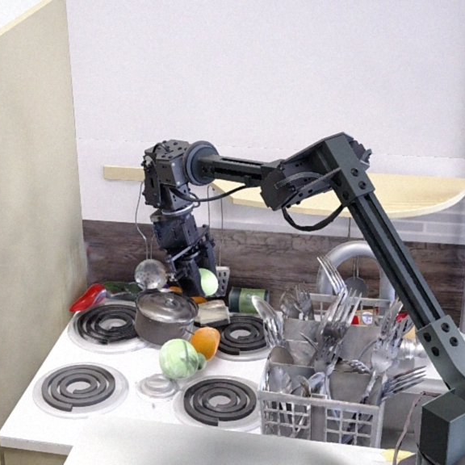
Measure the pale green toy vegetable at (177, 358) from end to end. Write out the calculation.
Physical size ≈ 5.5 cm
Edges: (163, 346), (194, 373)
Size in the image = sqrt((194 - 163)^2 + (373 - 346)^2) = 41 px
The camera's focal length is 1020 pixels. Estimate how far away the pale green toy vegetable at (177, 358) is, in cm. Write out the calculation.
Depth = focal length * physical size / size in the image = 1020 * 5.5 / 41 = 136.8 cm
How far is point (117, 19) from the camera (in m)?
1.409
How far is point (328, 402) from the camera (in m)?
1.127
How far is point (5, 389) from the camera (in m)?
1.305
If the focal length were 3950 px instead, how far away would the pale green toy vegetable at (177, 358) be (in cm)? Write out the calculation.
Depth = focal length * physical size / size in the image = 3950 * 5.5 / 41 = 529.9 cm
